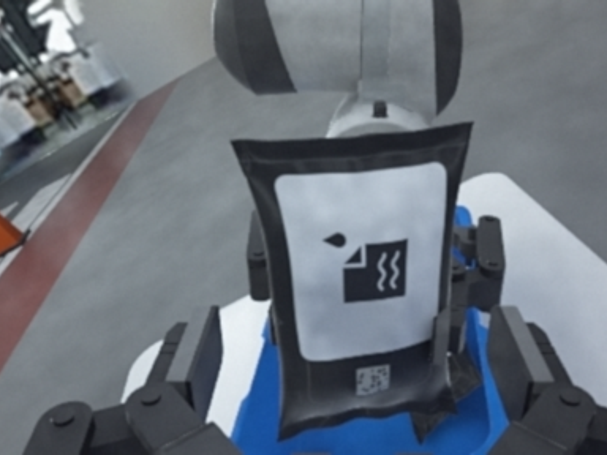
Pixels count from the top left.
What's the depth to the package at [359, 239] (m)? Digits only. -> 0.200
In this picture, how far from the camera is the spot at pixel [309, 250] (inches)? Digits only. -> 7.9
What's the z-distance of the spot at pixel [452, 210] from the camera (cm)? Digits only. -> 21.4
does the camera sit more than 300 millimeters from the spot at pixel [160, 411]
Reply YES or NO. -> NO
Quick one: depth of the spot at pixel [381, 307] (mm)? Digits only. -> 213
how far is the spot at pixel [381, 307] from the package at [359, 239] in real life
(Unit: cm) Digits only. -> 3.0
